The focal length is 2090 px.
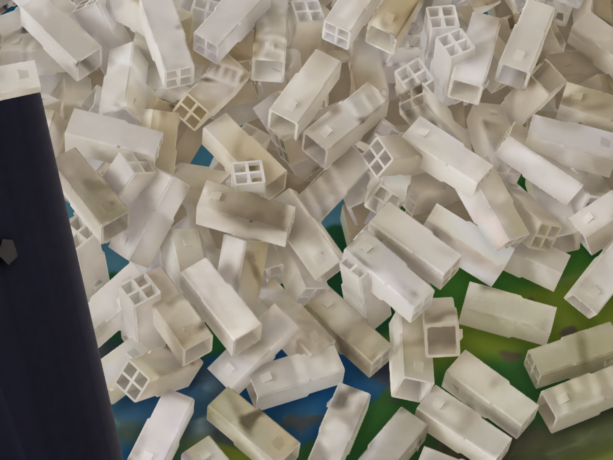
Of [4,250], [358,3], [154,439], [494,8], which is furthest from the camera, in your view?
[494,8]

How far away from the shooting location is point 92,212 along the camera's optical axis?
1.876ft

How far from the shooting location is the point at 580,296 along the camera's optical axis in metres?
0.59

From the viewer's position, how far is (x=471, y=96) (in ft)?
2.00

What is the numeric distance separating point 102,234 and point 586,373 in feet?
0.46

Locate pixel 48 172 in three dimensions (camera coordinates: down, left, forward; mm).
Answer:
(-8, 37, 297)

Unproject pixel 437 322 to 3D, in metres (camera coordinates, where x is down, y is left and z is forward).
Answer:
(0.025, -0.036, 0.576)

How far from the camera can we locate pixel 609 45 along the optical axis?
62.5cm

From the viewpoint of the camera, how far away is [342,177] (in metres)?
0.60

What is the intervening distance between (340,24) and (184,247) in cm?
7.9

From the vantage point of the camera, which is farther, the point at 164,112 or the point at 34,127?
the point at 164,112

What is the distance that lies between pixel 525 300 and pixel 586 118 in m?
0.06

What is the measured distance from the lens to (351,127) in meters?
0.59

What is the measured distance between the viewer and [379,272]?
0.58 metres

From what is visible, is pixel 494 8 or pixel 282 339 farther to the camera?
pixel 494 8

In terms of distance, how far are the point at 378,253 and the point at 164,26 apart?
3.54 inches

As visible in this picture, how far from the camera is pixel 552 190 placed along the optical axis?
1.995 feet

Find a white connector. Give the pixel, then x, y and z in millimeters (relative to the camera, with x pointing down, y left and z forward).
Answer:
[446,160], at (-20, -40, 596)
